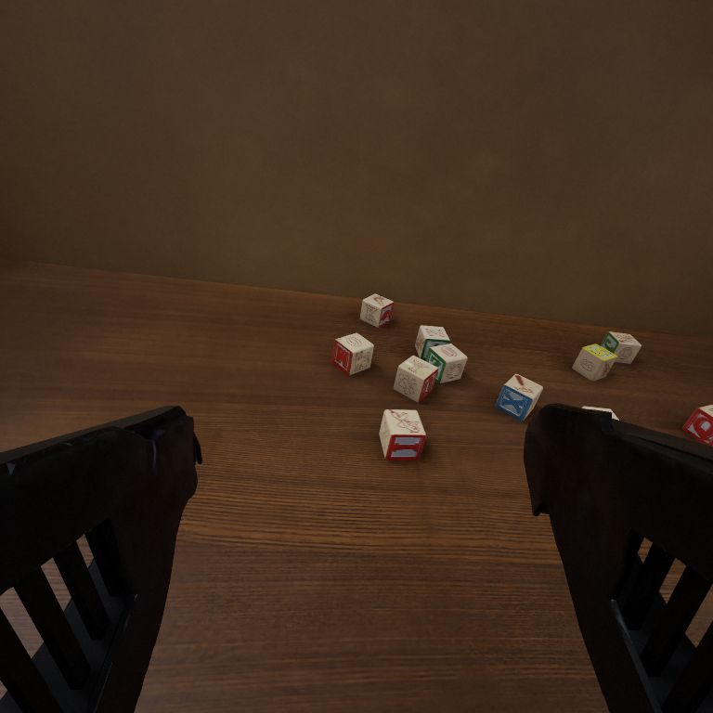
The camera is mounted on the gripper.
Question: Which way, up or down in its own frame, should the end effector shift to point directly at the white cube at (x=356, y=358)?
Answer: down

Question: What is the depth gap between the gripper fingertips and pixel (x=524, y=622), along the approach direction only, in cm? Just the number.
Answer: 8.5

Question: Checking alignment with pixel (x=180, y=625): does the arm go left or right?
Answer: left

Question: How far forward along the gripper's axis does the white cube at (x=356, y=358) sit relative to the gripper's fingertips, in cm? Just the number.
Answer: 31.1

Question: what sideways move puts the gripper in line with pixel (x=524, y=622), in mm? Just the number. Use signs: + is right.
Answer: 98

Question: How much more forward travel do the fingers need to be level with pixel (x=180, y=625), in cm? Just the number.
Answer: 6.9

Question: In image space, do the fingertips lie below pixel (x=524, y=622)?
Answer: no

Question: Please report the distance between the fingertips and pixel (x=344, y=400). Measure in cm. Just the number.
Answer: 31.6

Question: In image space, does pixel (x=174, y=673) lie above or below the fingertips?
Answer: below

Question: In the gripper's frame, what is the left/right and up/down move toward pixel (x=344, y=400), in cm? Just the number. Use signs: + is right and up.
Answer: -1.3, -16.3

